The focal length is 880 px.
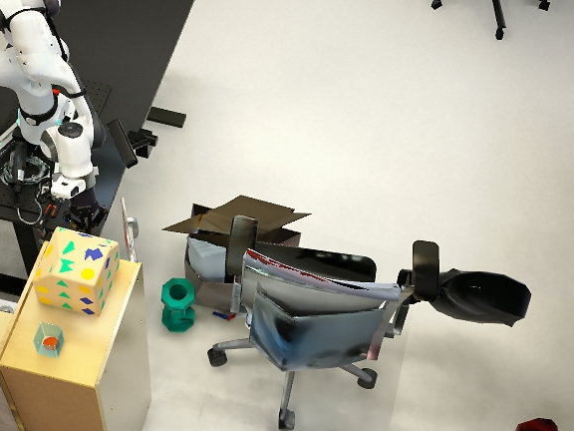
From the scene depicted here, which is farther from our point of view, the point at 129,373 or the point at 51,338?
the point at 129,373

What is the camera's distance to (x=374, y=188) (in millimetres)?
3974

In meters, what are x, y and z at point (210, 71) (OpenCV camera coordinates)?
(-0.369, -0.698, 4.266)

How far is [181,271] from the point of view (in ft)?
11.928

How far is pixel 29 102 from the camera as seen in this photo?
2812 mm

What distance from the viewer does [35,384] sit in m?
2.342

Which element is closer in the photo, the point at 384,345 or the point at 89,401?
the point at 89,401

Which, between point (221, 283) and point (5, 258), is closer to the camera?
point (221, 283)

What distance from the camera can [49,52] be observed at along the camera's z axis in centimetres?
236.6

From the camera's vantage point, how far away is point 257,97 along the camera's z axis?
4.204 m

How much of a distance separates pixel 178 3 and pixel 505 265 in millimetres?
1760

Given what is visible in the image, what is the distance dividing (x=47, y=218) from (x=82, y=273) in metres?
0.684

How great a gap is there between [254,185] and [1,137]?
125.2 cm

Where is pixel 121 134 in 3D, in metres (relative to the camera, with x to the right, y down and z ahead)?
(-0.500, -0.245, 2.649)

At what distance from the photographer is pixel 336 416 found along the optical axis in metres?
3.356

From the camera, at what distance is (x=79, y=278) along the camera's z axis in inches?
88.03

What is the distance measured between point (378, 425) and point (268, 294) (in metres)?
0.879
